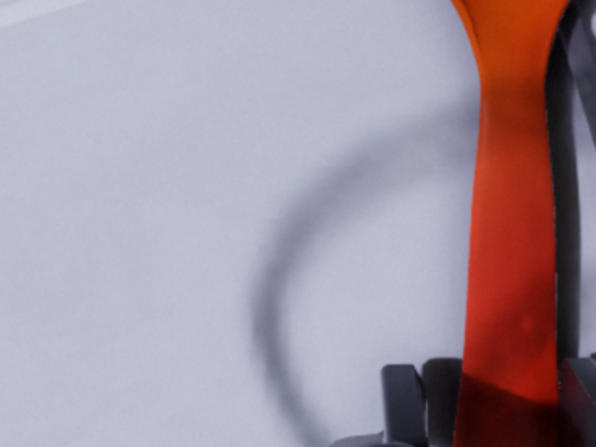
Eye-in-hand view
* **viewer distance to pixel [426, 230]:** 7 in
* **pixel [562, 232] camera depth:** 7 in
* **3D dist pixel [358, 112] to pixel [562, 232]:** 2 in
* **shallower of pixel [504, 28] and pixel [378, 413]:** Pixel [504, 28]
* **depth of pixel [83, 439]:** 7 in
